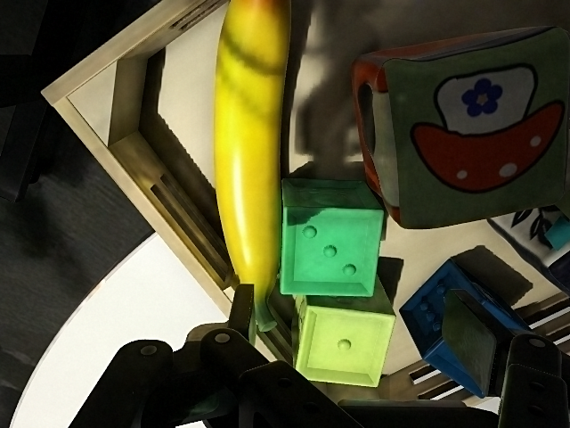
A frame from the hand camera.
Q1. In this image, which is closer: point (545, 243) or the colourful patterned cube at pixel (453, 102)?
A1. The colourful patterned cube at pixel (453, 102)

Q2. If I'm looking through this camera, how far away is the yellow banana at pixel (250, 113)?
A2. 21.0 cm

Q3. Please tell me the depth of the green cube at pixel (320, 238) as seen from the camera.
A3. 22.5 cm

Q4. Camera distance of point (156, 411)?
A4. 10.5 cm

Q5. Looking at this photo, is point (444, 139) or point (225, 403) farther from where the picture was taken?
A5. Point (444, 139)

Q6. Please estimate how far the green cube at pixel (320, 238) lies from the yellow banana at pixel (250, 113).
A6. 7.6 cm

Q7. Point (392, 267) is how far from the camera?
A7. 28.9 cm

